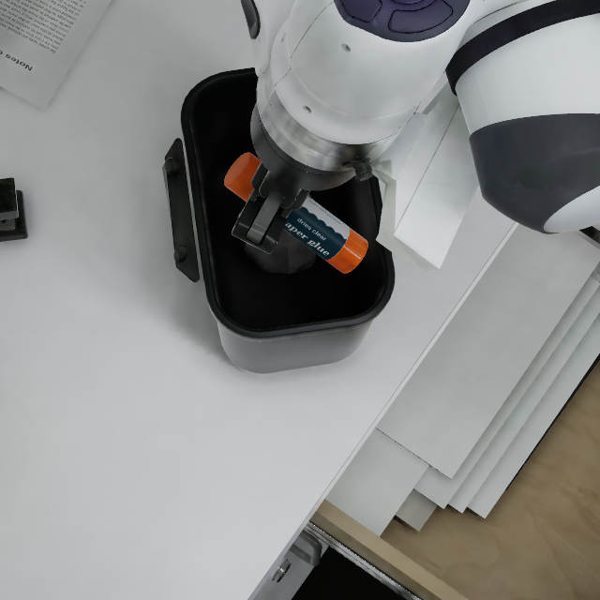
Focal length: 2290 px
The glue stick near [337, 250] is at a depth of 1.49 metres.
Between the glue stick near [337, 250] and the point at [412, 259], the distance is 0.18 metres.
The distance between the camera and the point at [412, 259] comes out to 1.32 metres.
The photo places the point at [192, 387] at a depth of 1.69 metres.
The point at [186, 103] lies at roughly 1.57 metres from the camera.
